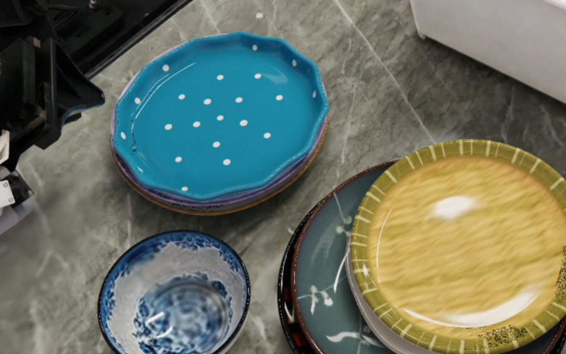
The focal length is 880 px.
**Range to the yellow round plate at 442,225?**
697 millimeters

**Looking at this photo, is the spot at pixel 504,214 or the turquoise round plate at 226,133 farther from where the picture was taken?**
the turquoise round plate at 226,133

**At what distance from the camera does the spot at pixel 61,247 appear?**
792 millimeters

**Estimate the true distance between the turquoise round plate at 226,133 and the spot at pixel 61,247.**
180 millimeters

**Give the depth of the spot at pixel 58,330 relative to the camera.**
746 millimeters

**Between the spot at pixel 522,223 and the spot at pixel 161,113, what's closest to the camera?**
the spot at pixel 522,223

